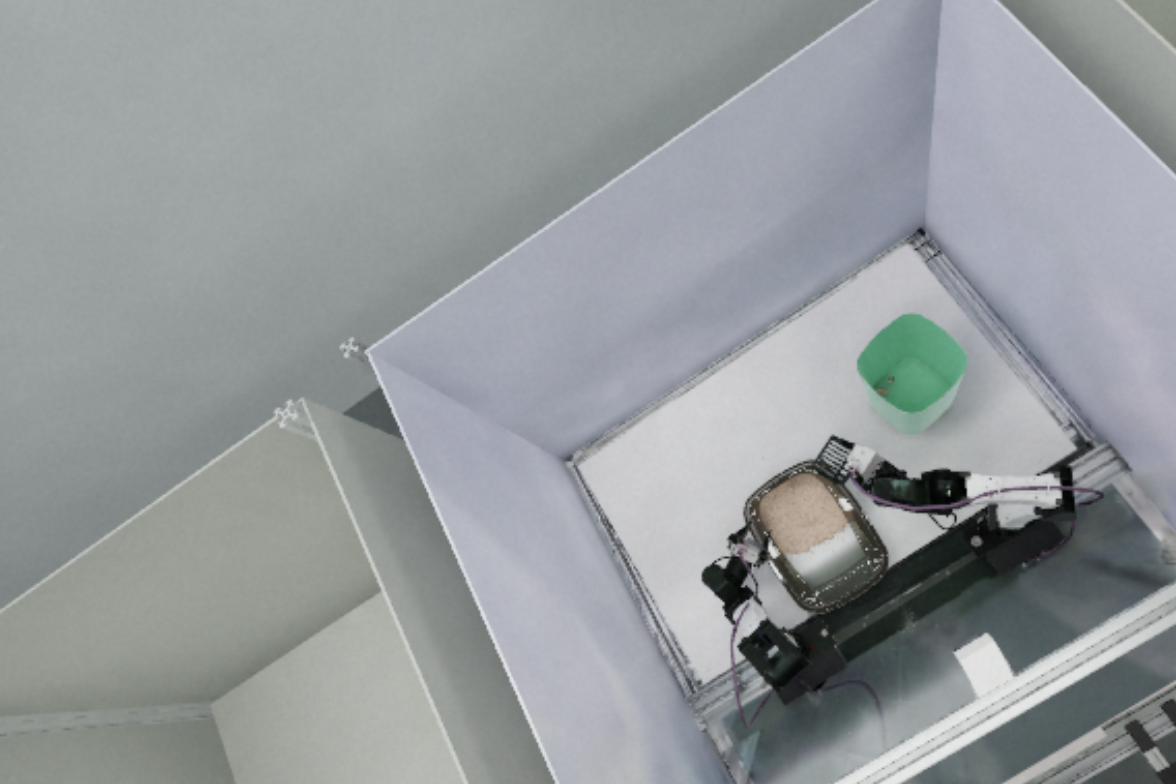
> Looking at the green waste bin, how wide is it in cm? Roughly is fine. Spell it out.
Twenty-seven centimetres.
> How far are the dark grey litter box at pixel x=829, y=559 and the green waste bin at pixel x=926, y=396 from each other in cm? Roughly is fine. Spell it out.
Forty-nine centimetres.
